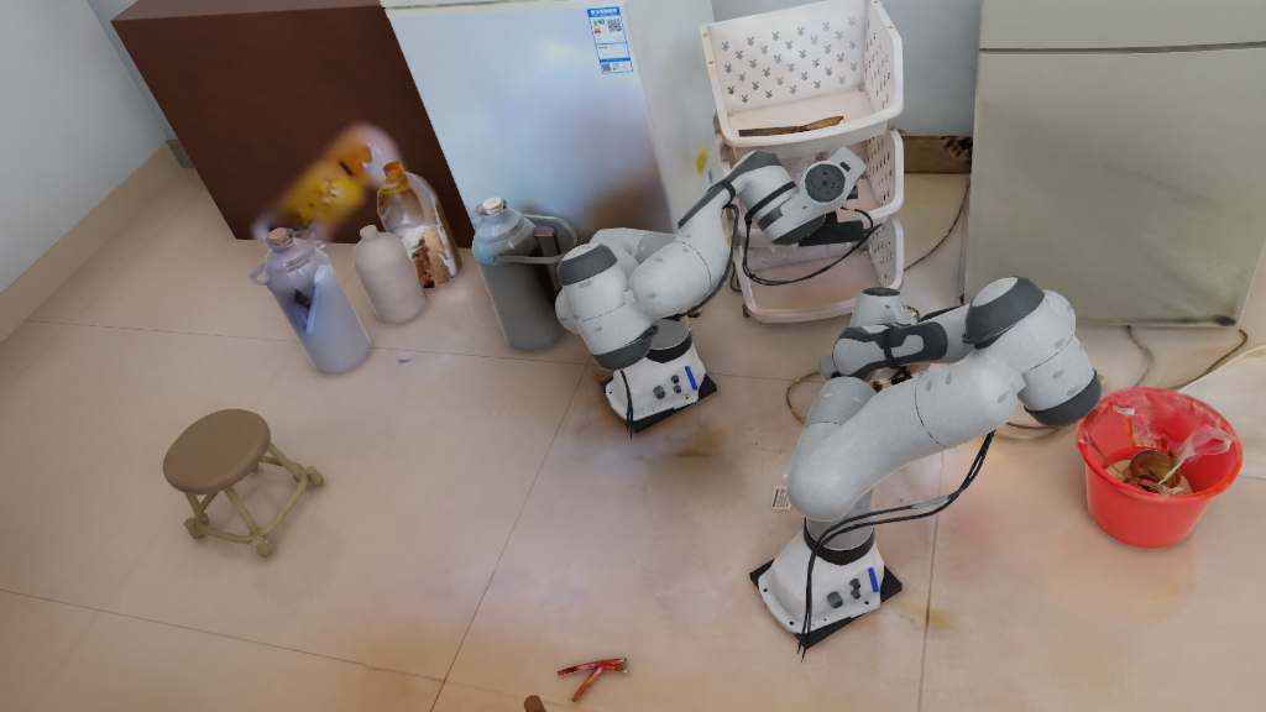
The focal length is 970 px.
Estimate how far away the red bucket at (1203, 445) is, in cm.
159.7
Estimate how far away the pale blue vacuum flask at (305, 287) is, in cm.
237.6
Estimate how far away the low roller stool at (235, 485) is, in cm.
199.1
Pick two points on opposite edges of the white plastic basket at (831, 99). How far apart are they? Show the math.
Actual size ≈ 34.9 cm
Edges: (713, 96), (902, 62)
Size in pixels = √((902 - 713)² + (96 - 62)²) = 192 px
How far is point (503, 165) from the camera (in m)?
2.17
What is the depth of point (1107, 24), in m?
1.57
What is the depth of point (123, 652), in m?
1.90
